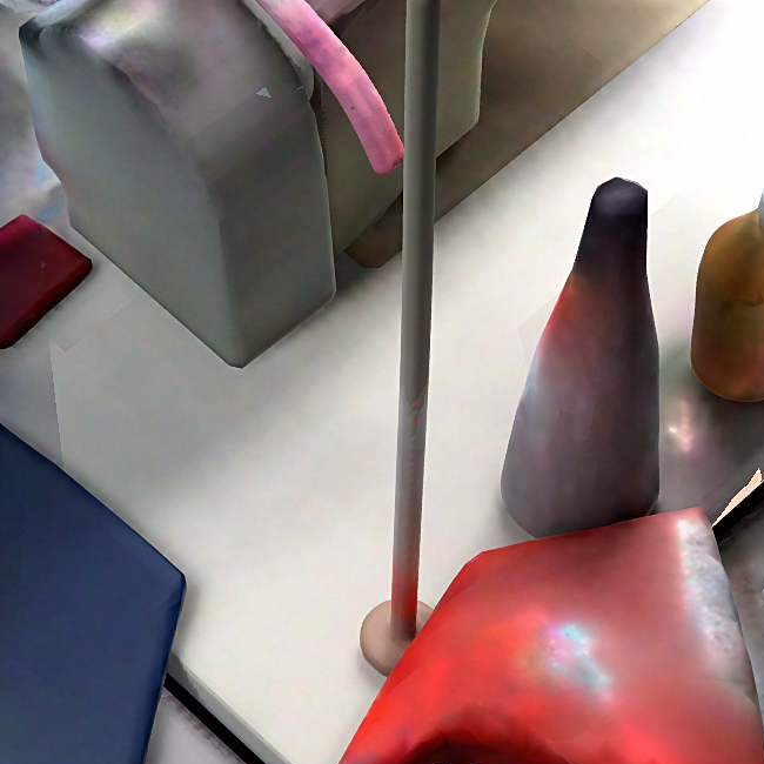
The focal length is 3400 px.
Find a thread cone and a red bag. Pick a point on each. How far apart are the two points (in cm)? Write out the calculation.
Thread cone: at (591, 334), depth ≈ 197.0 cm
Red bag: at (603, 710), depth ≈ 200.7 cm
Offset in the image plane ≈ 21.9 cm
Depth offset = 200.7 - 197.0 = 3.7 cm
Total distance = √(offset in the image plane² + depth offset²) = √(21.9² + 3.7²) = 22.2 cm
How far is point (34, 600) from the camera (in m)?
2.07
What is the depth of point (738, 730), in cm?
201.7
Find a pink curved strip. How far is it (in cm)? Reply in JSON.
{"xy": [348, 87], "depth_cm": 199.7}
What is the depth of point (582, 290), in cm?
195.5
